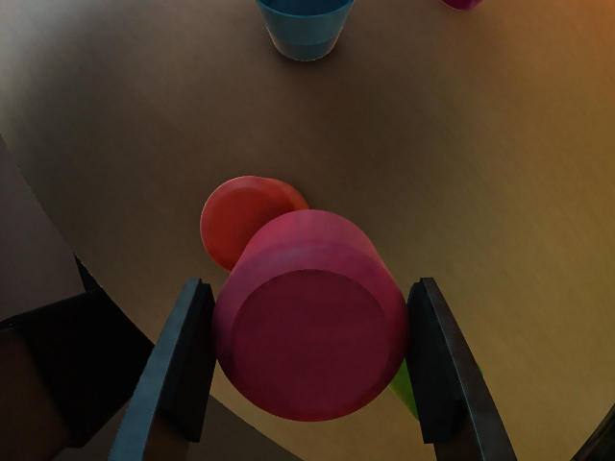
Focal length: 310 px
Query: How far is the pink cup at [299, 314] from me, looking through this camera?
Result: About 7.7 centimetres
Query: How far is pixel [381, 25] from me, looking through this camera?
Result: About 24.8 centimetres
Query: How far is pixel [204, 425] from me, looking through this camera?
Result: About 100.4 centimetres
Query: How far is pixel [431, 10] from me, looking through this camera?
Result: About 24.8 centimetres
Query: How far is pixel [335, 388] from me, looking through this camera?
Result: About 7.8 centimetres
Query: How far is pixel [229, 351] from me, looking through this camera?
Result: About 7.7 centimetres
